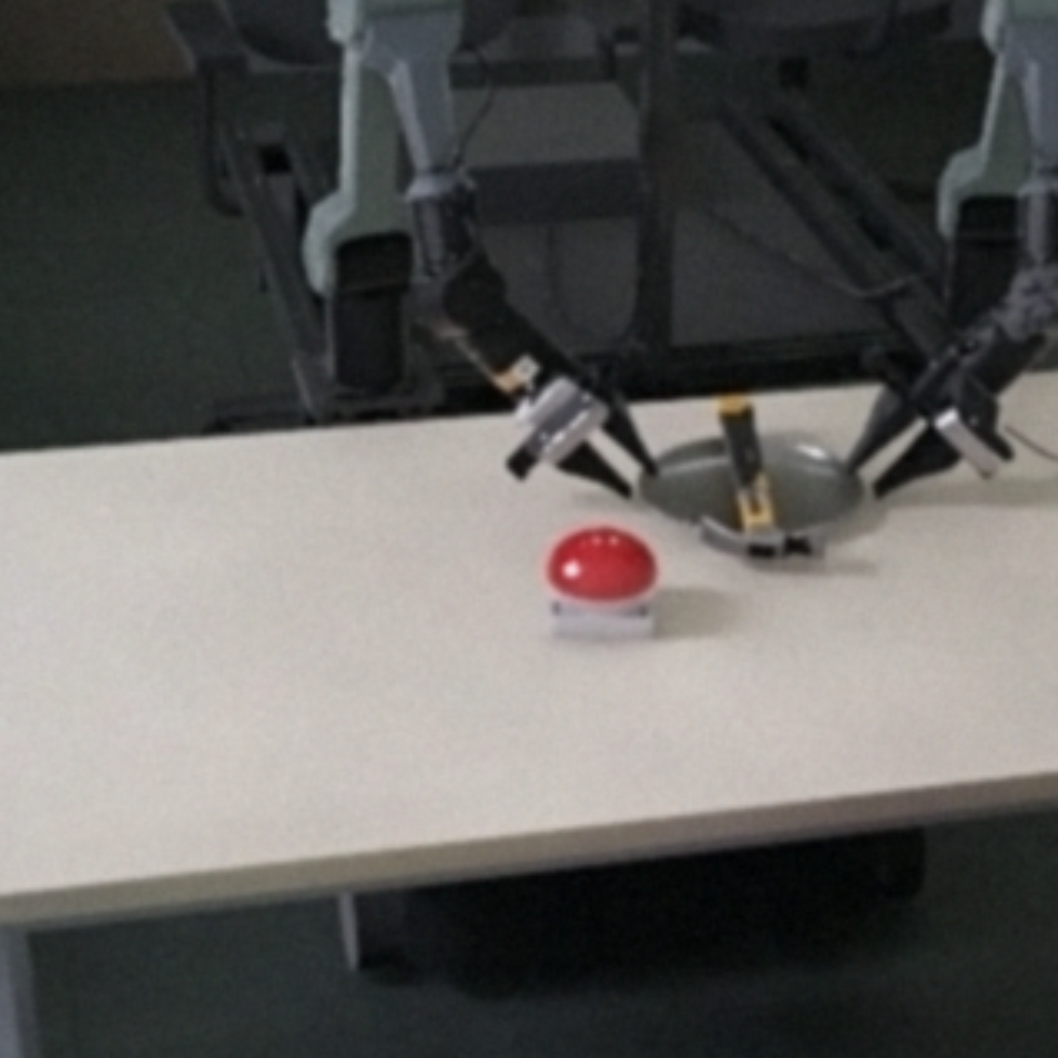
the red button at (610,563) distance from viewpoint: 217 cm
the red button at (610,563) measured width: 9 cm
